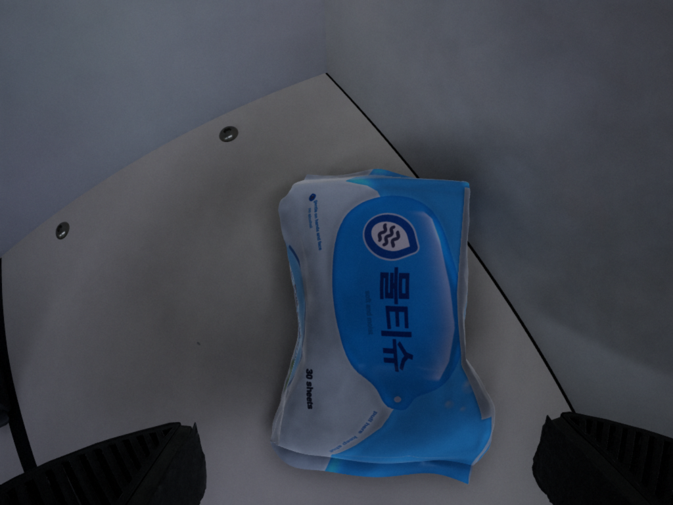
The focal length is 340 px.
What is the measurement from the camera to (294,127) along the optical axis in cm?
21.4

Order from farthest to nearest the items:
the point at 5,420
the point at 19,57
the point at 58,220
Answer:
the point at 58,220
the point at 5,420
the point at 19,57

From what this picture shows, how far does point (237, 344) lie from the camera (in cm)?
16.1

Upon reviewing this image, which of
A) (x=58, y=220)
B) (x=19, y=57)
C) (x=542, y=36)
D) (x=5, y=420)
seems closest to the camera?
(x=542, y=36)

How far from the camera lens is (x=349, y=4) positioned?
159 millimetres

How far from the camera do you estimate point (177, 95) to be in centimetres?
18.7

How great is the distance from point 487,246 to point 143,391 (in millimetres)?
197

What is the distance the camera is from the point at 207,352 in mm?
159

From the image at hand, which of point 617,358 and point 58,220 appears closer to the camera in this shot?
point 617,358

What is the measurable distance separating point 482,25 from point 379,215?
8.2 centimetres

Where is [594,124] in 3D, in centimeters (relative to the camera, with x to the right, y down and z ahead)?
(7.8, -3.9, 7.8)

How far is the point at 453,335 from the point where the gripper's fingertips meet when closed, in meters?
0.051

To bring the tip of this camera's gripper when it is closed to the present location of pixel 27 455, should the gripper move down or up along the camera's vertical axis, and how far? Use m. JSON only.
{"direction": "down", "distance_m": 0.075}

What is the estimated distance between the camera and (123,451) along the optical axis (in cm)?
6.1

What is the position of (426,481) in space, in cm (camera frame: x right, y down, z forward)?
(4.3, 10.9, 13.4)

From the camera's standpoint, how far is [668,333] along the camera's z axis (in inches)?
2.97

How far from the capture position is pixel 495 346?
0.159 m

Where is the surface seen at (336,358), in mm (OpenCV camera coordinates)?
(0, 35, 109)

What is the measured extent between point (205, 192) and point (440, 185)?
13.7 centimetres

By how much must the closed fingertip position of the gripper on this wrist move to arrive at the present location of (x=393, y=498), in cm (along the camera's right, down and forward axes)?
(1.6, 6.0, 5.3)

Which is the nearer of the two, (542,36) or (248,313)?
(542,36)

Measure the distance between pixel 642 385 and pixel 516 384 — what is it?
68 mm

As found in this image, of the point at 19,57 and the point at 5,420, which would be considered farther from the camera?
the point at 5,420

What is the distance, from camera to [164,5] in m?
0.131

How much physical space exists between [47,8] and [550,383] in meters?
0.321

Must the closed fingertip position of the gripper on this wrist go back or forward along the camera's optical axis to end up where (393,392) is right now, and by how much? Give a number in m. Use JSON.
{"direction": "forward", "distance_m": 0.028}

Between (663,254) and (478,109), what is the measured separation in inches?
3.55
